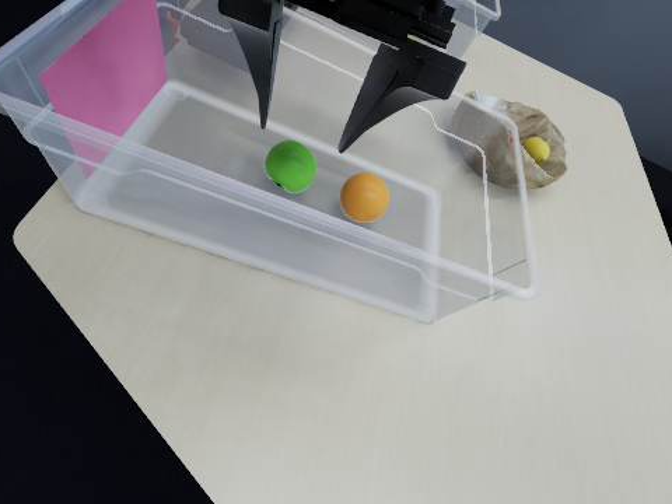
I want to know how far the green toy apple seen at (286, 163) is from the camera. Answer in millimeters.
272 millimetres.

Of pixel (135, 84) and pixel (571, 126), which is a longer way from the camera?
Pixel (571, 126).

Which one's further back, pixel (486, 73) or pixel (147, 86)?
Pixel (486, 73).

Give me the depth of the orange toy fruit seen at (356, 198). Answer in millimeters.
286 millimetres.

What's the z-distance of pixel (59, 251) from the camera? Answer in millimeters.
229 millimetres.

